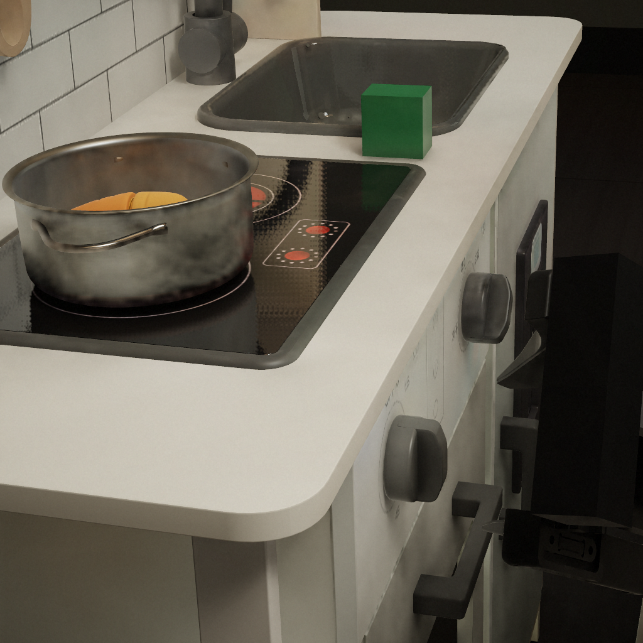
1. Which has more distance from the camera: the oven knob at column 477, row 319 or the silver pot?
The oven knob.
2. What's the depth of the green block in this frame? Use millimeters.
877 millimetres.
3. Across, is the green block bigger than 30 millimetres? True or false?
True.
